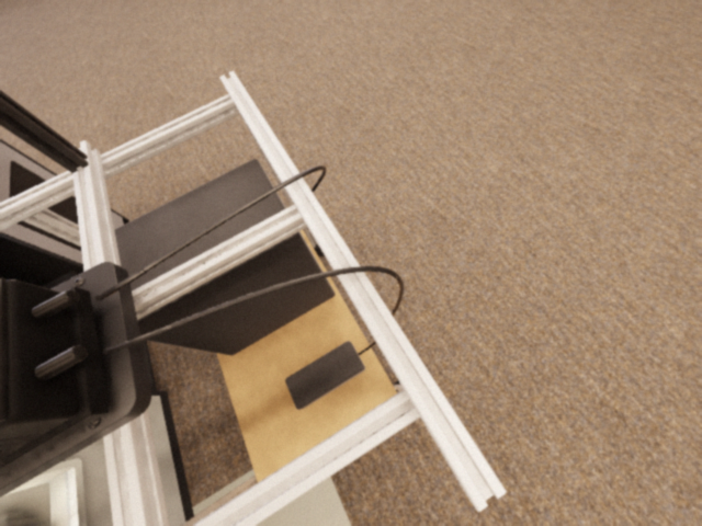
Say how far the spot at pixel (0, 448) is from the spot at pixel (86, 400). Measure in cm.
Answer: Approximately 3.7 centimeters.
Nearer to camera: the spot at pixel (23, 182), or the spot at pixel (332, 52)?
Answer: The spot at pixel (23, 182), by the look of it.
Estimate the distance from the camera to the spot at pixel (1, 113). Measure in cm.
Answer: Somewhere near 25.1 centimeters.
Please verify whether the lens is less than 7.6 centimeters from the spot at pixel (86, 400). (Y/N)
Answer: N
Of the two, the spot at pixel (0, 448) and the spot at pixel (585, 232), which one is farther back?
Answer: The spot at pixel (585, 232) is farther.
